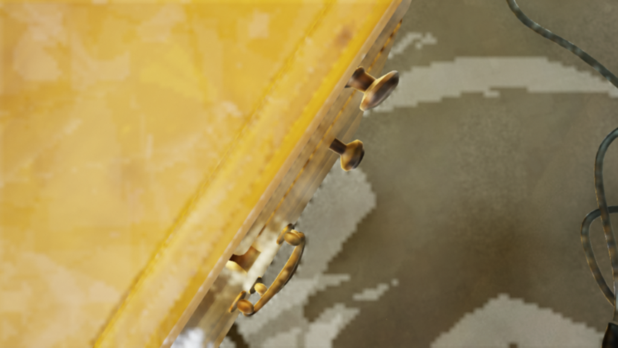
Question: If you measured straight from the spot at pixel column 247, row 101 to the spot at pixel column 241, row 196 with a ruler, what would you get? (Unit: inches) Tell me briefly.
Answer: Close to 1in.

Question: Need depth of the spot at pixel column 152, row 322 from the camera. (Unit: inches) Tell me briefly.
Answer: Approximately 8in.

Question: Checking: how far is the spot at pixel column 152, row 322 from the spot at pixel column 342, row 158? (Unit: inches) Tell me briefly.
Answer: About 12in, straight-line.

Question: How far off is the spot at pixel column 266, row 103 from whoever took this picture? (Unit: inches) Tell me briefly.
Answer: Maybe 8in.

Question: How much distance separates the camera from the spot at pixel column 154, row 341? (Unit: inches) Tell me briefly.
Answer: The depth is 8in.

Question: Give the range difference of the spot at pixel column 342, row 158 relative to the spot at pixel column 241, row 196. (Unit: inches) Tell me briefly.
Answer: by 11in

